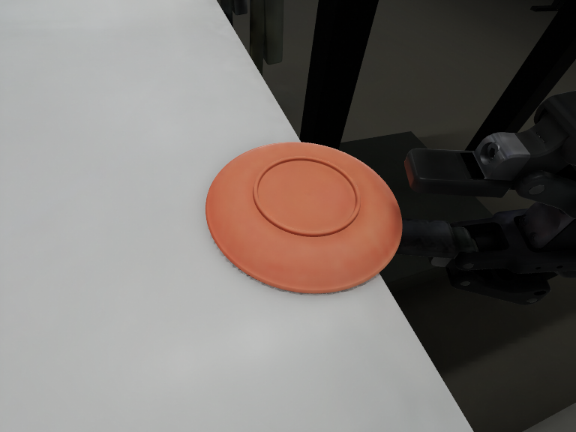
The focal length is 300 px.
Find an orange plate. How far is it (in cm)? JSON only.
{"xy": [333, 228], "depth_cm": 13.2}
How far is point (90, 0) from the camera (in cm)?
30.6
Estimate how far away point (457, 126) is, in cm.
161.8
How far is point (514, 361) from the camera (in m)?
0.845
